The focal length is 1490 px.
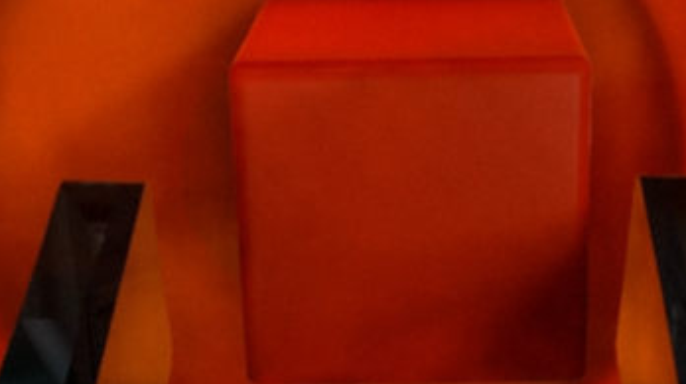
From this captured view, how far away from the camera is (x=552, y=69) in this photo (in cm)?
12.0

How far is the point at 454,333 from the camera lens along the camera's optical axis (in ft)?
0.418

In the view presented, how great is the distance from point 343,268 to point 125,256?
19mm

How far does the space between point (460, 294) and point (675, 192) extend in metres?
0.020

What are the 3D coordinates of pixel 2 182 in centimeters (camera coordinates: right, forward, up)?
(-3.5, 15.5, 0.1)

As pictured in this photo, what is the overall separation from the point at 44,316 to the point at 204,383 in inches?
2.05

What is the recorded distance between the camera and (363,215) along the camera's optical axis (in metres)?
0.124

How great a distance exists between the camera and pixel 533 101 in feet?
0.396

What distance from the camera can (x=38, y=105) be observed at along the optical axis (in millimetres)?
153

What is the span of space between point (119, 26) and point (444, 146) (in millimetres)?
44

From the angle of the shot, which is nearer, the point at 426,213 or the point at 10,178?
the point at 426,213

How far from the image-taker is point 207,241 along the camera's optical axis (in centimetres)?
15.8

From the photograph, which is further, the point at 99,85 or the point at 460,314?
the point at 99,85

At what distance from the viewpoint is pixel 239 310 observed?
6.30 inches

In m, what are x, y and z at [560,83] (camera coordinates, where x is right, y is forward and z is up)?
(0.018, 0.120, 0.009)

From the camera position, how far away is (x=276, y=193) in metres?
0.124

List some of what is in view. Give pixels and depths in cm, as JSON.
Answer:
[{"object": "red block", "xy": [355, 231], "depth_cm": 12.5}]
